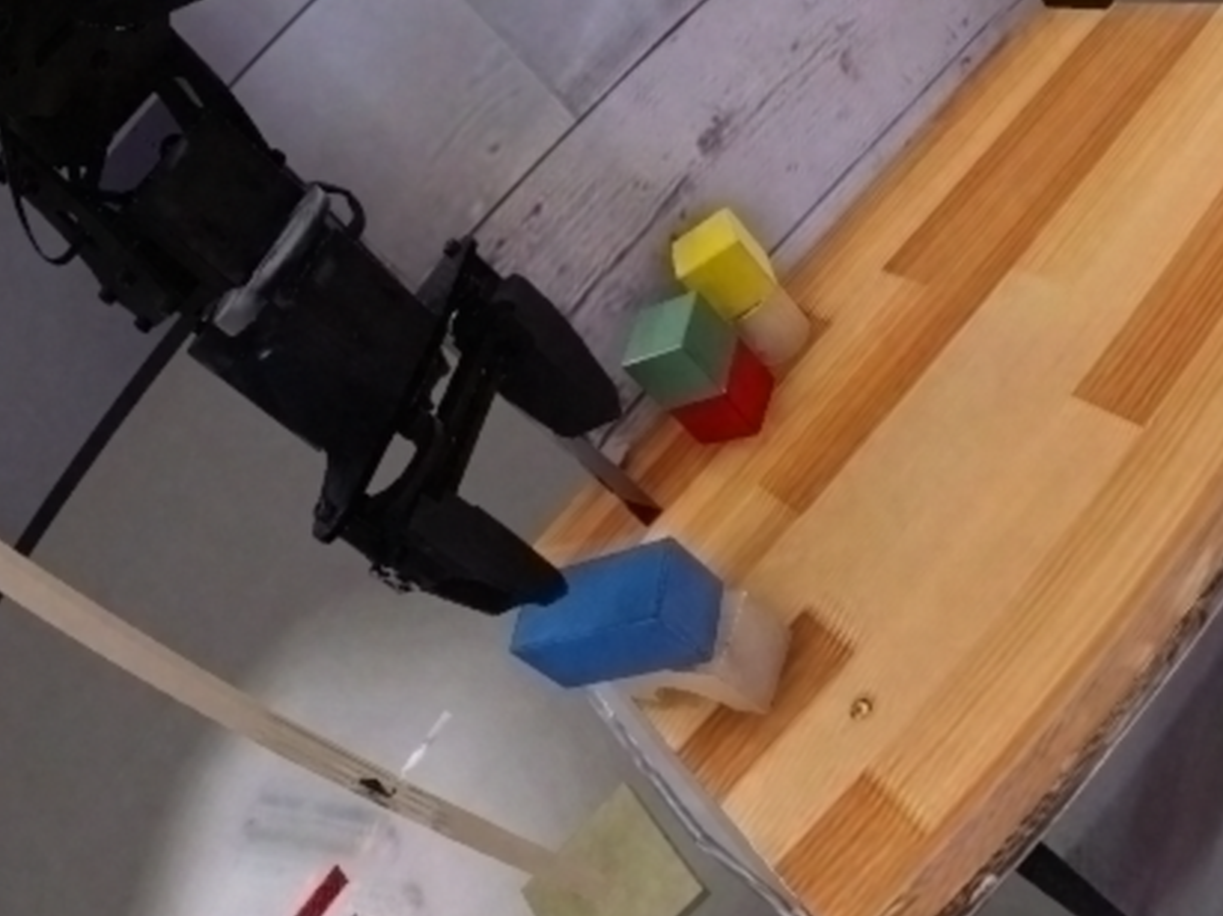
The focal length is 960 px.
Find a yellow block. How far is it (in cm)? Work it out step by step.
Location: (745, 275)
Edge pixels: (696, 228), (749, 308)
Size in the image = sqrt((749 - 696)^2 + (308 - 228)^2) = 96 px
Actual size ≈ 3.9 cm
Depth = focal length * actual size / size in the image = 960 * 3.9 / 96 = 39.0 cm
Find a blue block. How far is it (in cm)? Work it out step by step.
Location: (617, 631)
Edge pixels: (515, 632), (722, 592)
Size in the image = sqrt((722 - 515)^2 + (632 - 592)^2) = 211 px
Actual size ≈ 6.7 cm
Depth = focal length * actual size / size in the image = 960 * 6.7 / 211 = 30.5 cm
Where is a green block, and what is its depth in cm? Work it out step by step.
Location: (665, 343)
Edge pixels: (644, 389), (719, 314)
Size in the image = sqrt((719 - 644)^2 + (389 - 314)^2) = 106 px
Actual size ≈ 4.0 cm
Depth = focal length * actual size / size in the image = 960 * 4.0 / 106 = 36.2 cm
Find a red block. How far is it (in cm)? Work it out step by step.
Location: (724, 417)
Edge pixels: (696, 438), (764, 368)
Size in the image = sqrt((764 - 696)^2 + (438 - 368)^2) = 98 px
Actual size ≈ 4.0 cm
Depth = focal length * actual size / size in the image = 960 * 4.0 / 98 = 39.2 cm
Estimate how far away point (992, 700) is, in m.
0.252
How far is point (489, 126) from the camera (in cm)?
34.0
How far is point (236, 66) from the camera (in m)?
0.288
